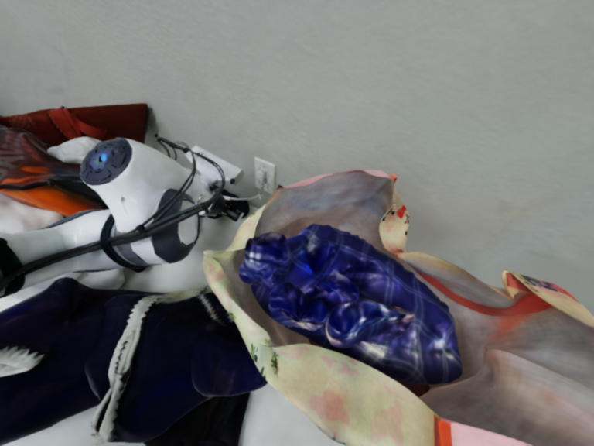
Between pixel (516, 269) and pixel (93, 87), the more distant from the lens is pixel (93, 87).
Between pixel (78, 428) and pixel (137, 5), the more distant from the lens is pixel (137, 5).
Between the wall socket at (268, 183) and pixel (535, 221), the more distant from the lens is the wall socket at (268, 183).
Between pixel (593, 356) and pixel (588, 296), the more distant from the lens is pixel (588, 296).
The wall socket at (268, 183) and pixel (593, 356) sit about twenty-five inches from each other.
